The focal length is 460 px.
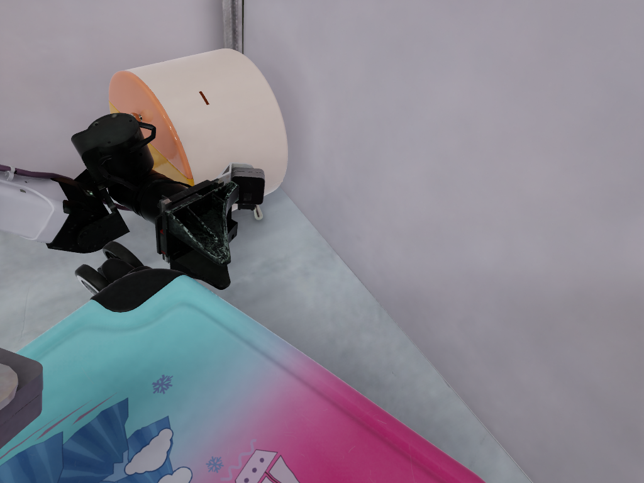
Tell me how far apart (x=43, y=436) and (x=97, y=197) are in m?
0.31

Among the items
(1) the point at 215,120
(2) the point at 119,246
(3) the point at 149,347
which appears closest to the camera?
(3) the point at 149,347

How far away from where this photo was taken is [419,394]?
25.03 inches

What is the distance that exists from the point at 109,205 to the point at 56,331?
0.656 feet

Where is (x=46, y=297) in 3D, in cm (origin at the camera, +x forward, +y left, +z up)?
(66.0, 39.1, -8.0)

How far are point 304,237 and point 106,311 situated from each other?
45.6 cm

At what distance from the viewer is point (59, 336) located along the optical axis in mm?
365

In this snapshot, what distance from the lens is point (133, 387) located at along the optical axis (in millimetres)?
344

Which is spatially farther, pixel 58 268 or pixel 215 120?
pixel 58 268

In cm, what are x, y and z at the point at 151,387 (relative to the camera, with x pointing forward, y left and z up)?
(34.5, 12.7, -10.9)

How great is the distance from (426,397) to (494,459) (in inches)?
4.27

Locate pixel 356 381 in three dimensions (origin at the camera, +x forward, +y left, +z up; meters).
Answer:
(0.637, -0.048, -0.192)

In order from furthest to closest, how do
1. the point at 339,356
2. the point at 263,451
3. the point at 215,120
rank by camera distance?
1. the point at 339,356
2. the point at 215,120
3. the point at 263,451

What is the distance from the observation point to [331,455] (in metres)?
0.33

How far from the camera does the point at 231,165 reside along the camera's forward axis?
58.2cm

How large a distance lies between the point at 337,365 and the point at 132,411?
359 millimetres

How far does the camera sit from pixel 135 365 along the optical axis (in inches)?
13.99

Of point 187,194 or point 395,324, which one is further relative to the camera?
point 395,324

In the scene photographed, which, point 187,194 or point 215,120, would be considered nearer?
point 187,194

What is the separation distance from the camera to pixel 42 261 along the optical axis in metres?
0.70

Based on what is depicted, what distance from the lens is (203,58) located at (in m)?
0.66

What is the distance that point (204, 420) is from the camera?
1.097ft

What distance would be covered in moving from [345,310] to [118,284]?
0.38 m
